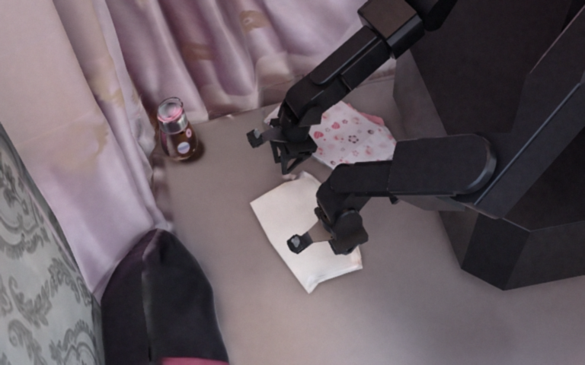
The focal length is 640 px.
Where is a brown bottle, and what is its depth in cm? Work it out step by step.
Position in the image: (189, 140)
Edges: (161, 146), (196, 136)
Apparent size = sqrt((196 - 161)^2 + (146 - 136)^2) = 36 px
True size: about 8.3 cm
Distance from the camera = focal length * true size / apparent size = 640 * 8.3 / 36 = 147.6 cm
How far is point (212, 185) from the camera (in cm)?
145.0
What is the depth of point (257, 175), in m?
1.460
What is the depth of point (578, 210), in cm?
107.4
